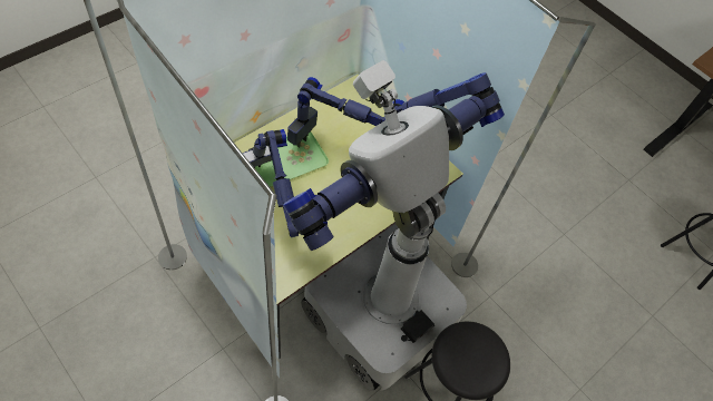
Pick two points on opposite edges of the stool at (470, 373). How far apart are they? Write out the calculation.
Physical size ≈ 31.0 cm
Opposite edges: (433, 343), (496, 394)
Apparent size = sqrt((496 - 433)^2 + (394 - 343)^2) = 81 px
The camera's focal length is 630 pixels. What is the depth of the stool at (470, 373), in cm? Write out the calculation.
Depth = focal length * physical size / apparent size = 630 * 31.0 / 81 = 241.1 cm
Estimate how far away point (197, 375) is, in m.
2.88
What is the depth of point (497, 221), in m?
3.48
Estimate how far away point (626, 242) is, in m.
3.48
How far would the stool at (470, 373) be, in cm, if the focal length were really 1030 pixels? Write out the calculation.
Depth = focal length * physical size / apparent size = 1030 * 31.0 / 81 = 394.2 cm
